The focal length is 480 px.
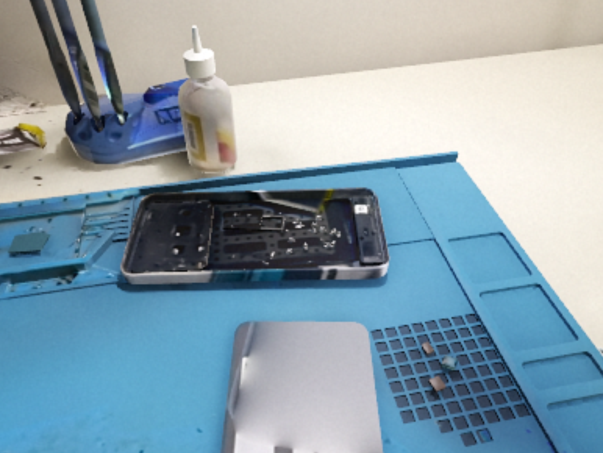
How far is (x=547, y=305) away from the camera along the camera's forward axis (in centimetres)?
27.7

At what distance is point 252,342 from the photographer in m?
0.252

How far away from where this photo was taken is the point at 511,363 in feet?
0.804

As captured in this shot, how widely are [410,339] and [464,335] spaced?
0.031 meters

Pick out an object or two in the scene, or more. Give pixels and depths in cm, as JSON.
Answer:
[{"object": "white bottle", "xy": [210, 133], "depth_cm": 34.3}]

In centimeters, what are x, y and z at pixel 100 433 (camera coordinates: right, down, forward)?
(-9.4, 9.7, 22.0)

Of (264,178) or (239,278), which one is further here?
(264,178)

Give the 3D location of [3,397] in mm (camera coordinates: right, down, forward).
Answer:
(-147, 85, 232)

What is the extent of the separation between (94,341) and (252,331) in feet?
0.281

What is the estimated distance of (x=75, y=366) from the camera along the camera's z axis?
245 millimetres

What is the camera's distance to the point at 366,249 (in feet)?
0.967

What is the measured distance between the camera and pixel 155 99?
35.8 cm

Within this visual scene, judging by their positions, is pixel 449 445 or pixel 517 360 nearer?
pixel 449 445

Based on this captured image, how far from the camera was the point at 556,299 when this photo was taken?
0.905ft

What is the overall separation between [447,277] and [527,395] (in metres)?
0.081

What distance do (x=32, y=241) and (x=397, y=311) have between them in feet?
0.769

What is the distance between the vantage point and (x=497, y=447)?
21.7 centimetres

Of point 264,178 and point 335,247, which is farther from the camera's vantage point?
point 264,178
